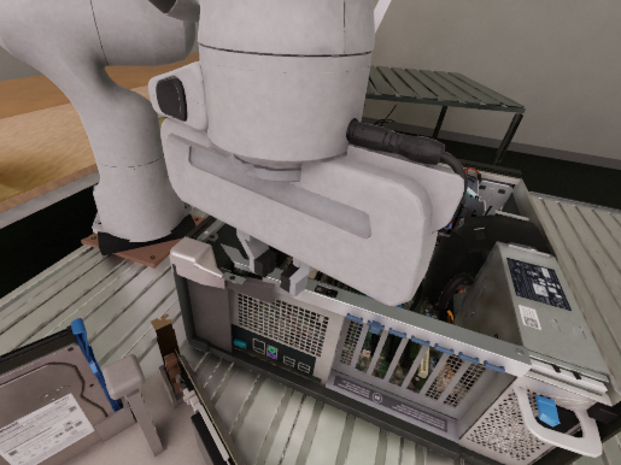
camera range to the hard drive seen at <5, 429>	24 cm
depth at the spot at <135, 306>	47 cm
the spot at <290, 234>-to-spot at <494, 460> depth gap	16 cm
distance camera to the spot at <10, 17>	34 cm
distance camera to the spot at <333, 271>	19 cm
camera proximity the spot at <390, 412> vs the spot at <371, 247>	the spot at <371, 247>
